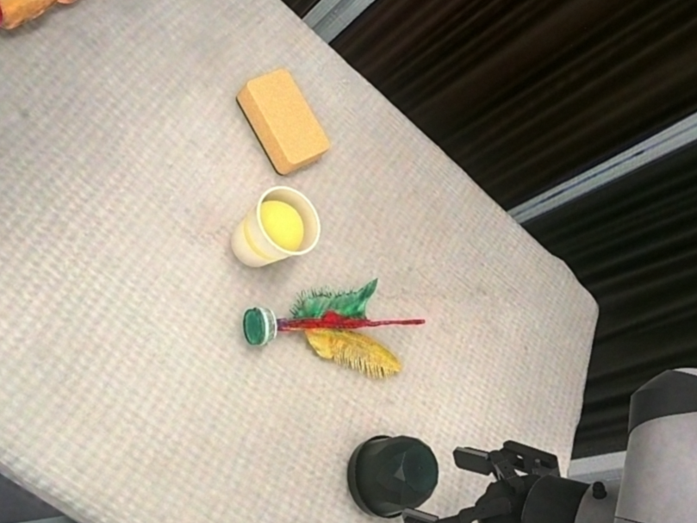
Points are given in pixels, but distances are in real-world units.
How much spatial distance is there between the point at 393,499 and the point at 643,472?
0.295m

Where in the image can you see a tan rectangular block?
(273, 91)

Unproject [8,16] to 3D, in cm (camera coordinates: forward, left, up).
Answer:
(71.3, 31.1, 22.4)

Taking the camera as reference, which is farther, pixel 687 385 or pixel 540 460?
pixel 540 460

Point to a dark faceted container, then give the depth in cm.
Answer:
(381,480), 75.2 cm

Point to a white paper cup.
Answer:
(299,204)

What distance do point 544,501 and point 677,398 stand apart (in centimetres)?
18.1

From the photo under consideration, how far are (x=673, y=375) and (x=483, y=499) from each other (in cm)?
24.0

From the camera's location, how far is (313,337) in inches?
32.02

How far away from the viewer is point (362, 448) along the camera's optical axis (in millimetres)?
798

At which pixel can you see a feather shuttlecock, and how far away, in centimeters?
(364,346), 85.2 centimeters

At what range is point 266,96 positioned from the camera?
86.0 cm

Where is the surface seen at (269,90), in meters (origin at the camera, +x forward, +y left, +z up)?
(0.866, 0.089, 0.191)

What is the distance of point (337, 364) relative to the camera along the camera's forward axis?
82.9cm

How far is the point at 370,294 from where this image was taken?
0.849 metres

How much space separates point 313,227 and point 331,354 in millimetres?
139

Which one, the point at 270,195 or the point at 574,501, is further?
the point at 270,195

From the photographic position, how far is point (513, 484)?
69.5cm

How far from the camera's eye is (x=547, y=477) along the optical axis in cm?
66.9

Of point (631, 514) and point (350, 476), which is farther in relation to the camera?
point (350, 476)

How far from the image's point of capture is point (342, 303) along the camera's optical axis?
832 mm
